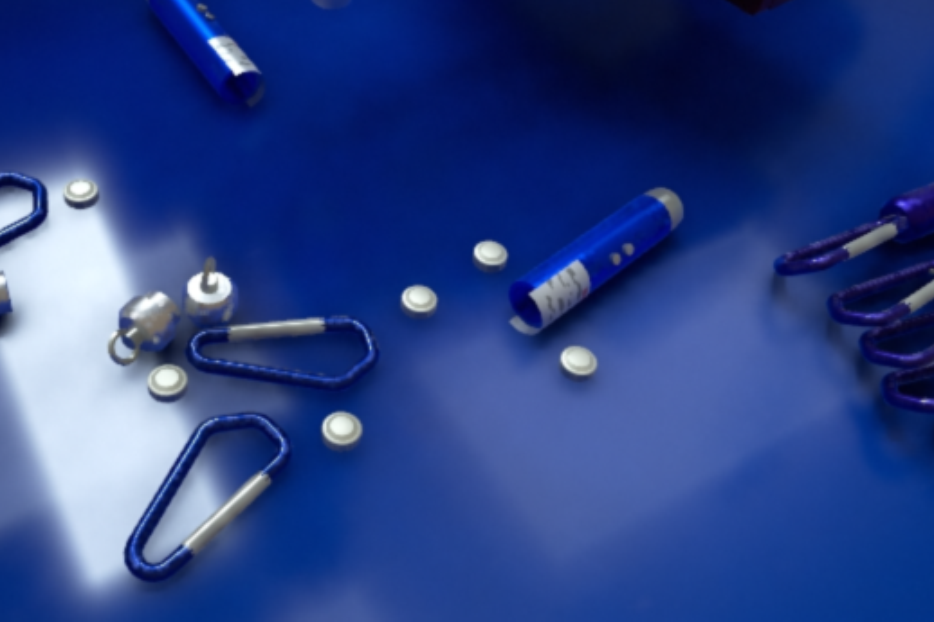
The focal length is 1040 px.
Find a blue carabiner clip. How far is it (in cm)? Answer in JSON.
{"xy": [233, 368], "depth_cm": 23.9}
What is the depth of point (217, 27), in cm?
31.2
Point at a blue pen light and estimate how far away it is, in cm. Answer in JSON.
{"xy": [231, 80], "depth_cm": 31.4}
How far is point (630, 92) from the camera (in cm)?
33.2
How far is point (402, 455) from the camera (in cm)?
23.2
